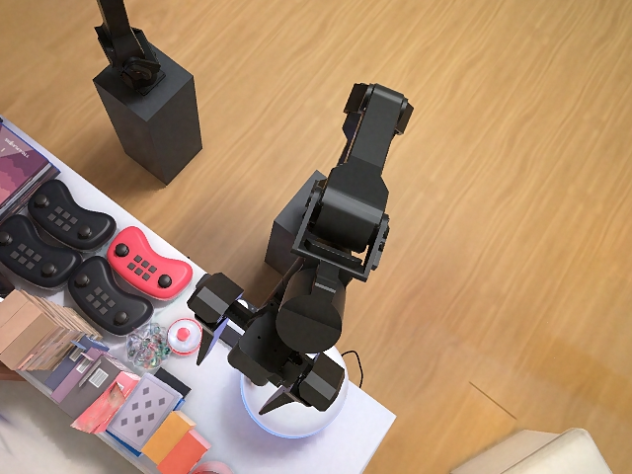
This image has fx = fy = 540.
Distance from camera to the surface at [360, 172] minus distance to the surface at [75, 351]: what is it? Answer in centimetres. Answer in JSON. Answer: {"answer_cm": -29.4}
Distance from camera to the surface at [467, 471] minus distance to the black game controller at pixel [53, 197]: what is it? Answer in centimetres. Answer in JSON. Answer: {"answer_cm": 29.2}
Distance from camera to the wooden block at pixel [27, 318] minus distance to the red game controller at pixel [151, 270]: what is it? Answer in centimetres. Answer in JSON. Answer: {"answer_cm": -23.4}
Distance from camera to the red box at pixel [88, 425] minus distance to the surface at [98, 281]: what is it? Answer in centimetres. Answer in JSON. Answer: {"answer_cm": -15.1}
